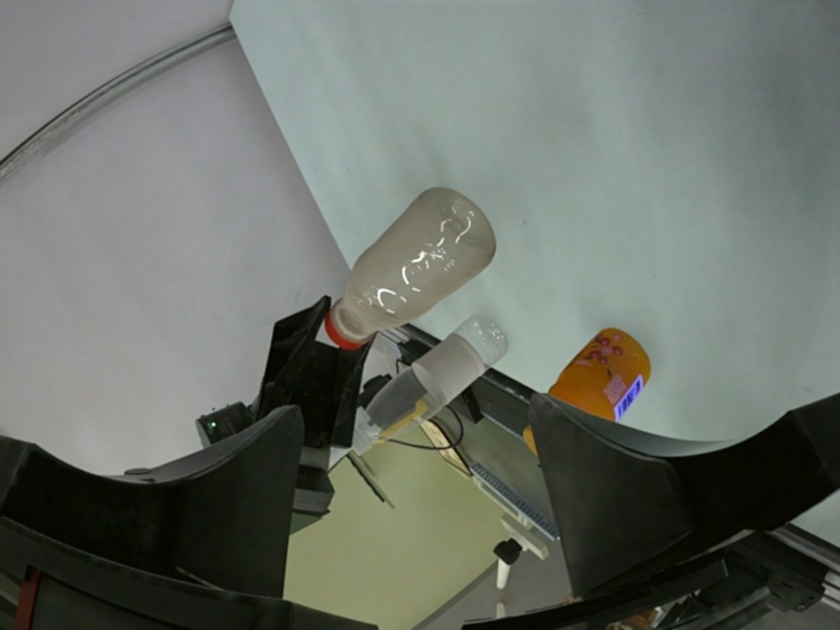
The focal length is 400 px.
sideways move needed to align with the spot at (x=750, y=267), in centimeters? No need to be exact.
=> Looks like 20 centimeters to the right.
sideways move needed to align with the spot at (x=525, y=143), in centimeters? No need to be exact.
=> Looks like 9 centimeters to the right.
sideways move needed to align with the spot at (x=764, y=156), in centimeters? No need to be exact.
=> Looks like 18 centimeters to the right.
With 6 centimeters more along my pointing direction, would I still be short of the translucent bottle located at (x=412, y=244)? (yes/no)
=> Yes
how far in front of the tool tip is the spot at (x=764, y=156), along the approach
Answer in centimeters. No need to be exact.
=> About 7 centimeters, forward only.
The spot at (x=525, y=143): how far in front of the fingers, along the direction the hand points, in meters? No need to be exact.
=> Around 0.21 meters forward.
